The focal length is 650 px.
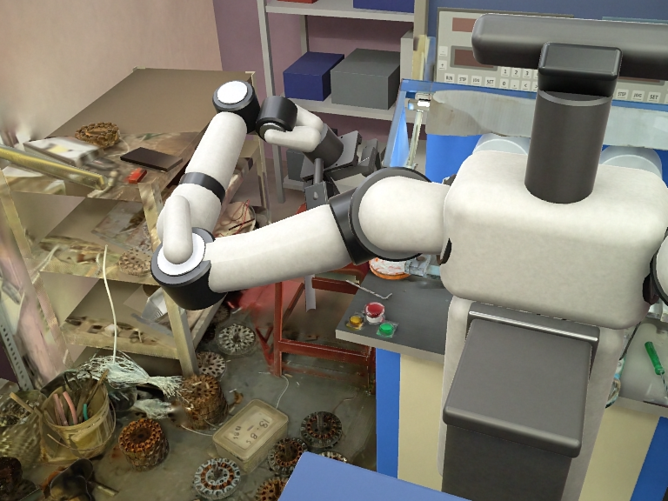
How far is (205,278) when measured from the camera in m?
0.777

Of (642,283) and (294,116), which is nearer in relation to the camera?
(642,283)

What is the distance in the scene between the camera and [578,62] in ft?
1.653

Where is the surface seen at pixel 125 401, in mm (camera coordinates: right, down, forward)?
(-681, 493, 2138)

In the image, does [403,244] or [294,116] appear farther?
[294,116]

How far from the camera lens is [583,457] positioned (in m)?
0.703

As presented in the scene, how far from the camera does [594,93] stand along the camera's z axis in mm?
524

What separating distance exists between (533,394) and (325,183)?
0.510 m

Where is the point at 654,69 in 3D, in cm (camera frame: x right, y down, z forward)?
(25.0, -14.2, 51.1)

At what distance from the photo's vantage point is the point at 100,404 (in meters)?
2.129

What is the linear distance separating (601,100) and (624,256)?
0.136 metres

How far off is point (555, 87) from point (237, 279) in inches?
16.52

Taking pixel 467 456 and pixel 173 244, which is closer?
pixel 467 456

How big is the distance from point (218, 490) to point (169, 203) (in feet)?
4.245

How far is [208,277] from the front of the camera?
78.0 centimetres

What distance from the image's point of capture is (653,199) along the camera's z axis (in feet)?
1.865

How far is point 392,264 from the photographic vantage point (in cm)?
139.4
